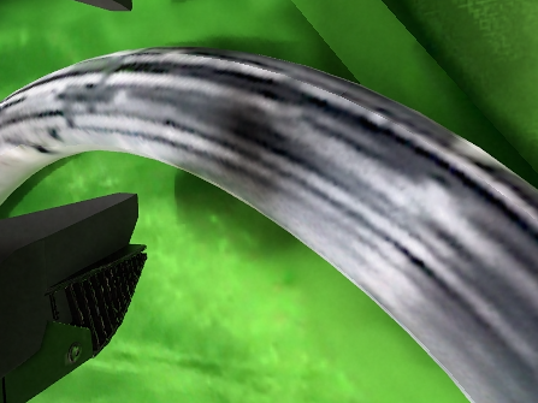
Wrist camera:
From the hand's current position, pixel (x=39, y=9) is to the left.
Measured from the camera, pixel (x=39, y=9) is twenty-three centimetres away.
